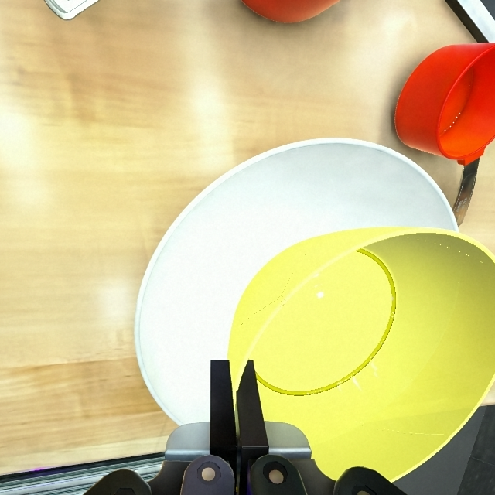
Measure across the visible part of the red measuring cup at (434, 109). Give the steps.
Physical size ≈ 6.7 cm
Edge pixels: (400, 93), (494, 138)
Size in pixels = √((494 - 400)² + (138 - 93)²) = 104 px
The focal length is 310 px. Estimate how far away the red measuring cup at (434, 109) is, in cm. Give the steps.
Depth = focal length · physical size / size in pixels = 310 · 6.7 / 104 = 20.0 cm
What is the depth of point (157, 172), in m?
0.192
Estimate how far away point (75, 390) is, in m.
0.227
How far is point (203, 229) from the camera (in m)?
0.165
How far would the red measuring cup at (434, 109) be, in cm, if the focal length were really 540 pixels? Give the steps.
Depth = focal length · physical size / size in pixels = 540 · 6.7 / 104 = 34.8 cm
